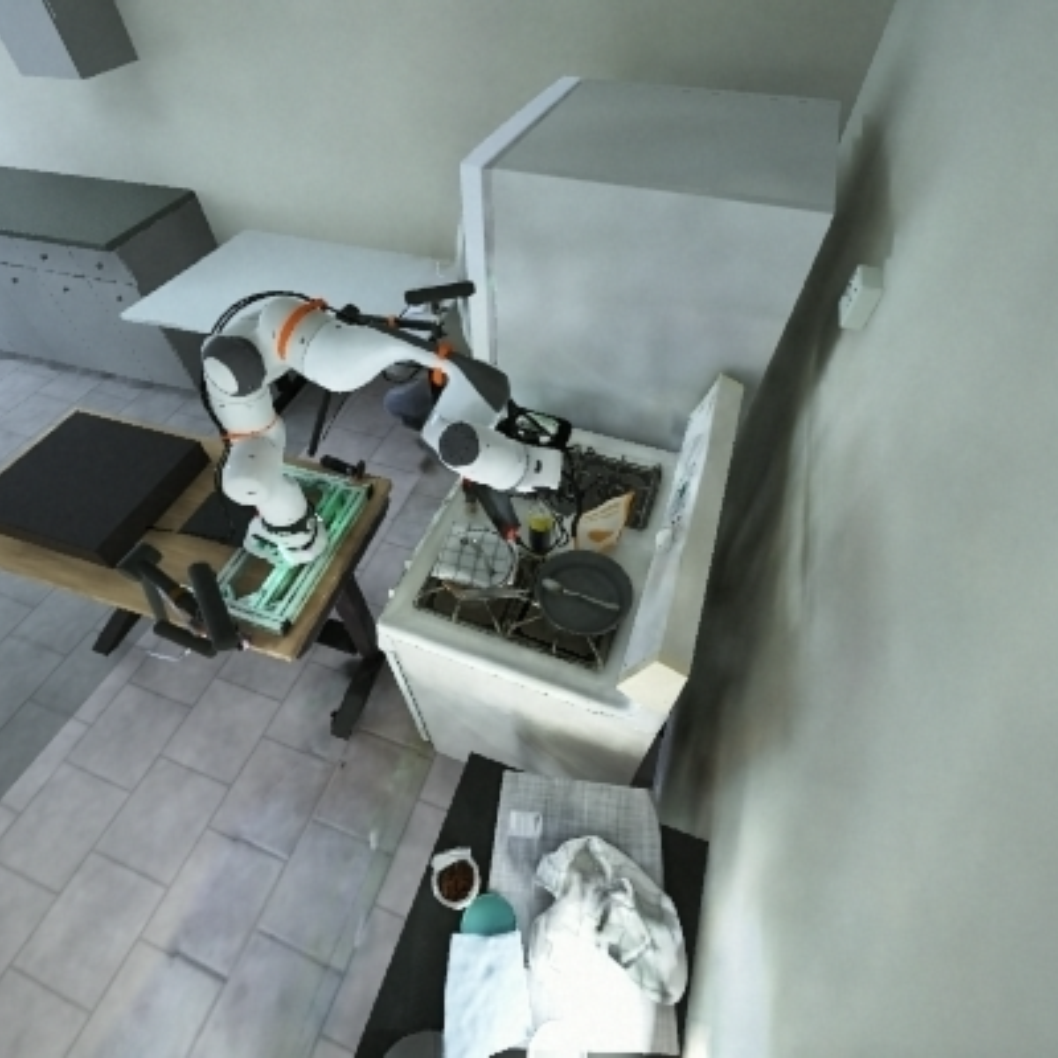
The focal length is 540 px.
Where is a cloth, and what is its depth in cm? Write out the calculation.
Position in the image: (472, 985)
Edge pixels: (444, 994), (528, 994)
Apparent span = 528 − 444 = 84 px
Physical span ≈ 14.1 cm
Distance = focal length × physical span / apparent span = 540 × 14.1 / 84 = 90.6 cm
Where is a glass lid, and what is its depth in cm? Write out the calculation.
Position in the image: (482, 559)
Edge pixels: (449, 559), (515, 559)
Apparent span = 515 − 449 = 66 px
Physical span ≈ 14.7 cm
Distance = focal length × physical span / apparent span = 540 × 14.7 / 66 = 120.3 cm
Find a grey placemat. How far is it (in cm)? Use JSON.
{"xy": [559, 810], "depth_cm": 109.7}
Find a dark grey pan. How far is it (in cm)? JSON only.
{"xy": [577, 609], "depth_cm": 115.4}
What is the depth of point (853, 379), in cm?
99.6
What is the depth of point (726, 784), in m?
1.079
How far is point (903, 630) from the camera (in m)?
0.591
